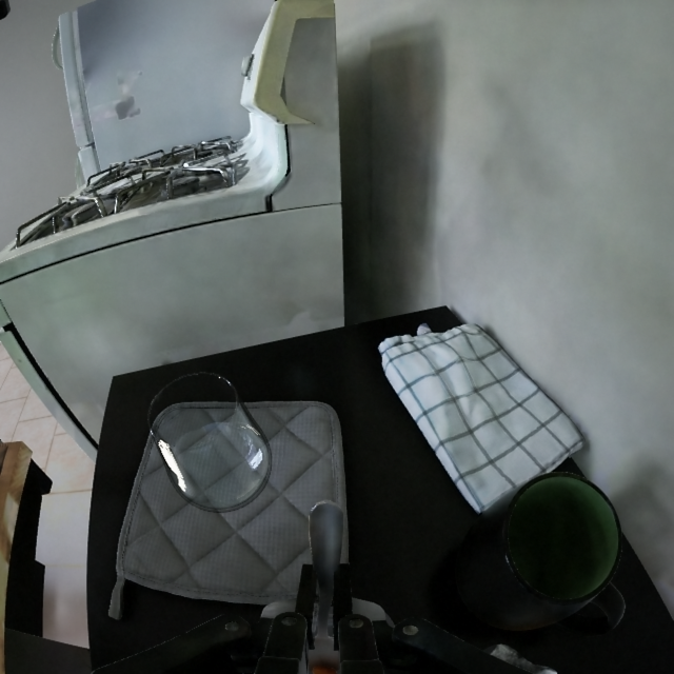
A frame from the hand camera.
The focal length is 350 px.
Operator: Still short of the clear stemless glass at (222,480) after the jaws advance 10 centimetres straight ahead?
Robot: No
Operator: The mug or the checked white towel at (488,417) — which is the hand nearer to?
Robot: mug
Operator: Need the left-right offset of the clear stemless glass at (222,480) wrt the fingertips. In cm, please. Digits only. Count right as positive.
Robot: -7.5
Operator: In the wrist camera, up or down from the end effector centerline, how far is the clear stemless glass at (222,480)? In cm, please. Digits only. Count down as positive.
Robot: -1.7
